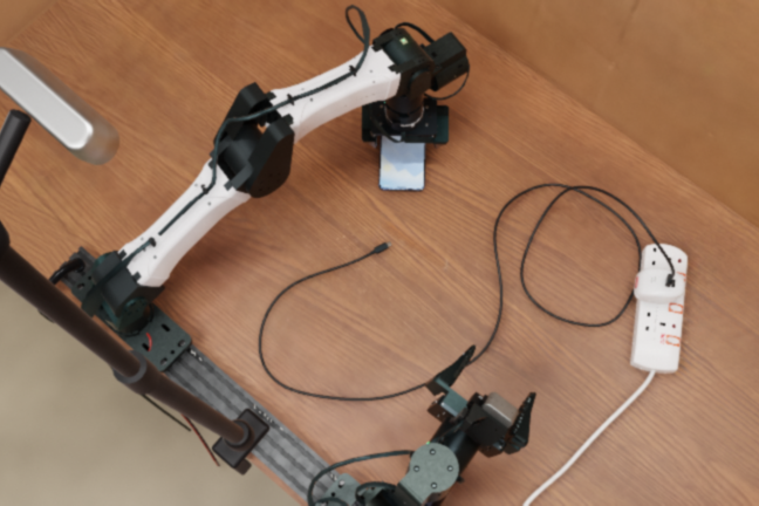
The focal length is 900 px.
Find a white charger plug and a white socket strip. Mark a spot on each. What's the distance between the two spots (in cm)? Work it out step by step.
White charger plug: pixel (647, 279), depth: about 136.3 cm
White socket strip: pixel (655, 346), depth: about 135.4 cm
Offset in the image plane: about 10.1 cm
Depth offset = 136.3 - 135.4 = 0.9 cm
Distance = sqrt(offset in the image plane^2 + depth offset^2) = sqrt(10.1^2 + 0.9^2) = 10.1 cm
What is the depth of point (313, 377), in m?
1.363
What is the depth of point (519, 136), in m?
1.508
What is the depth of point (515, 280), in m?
1.418
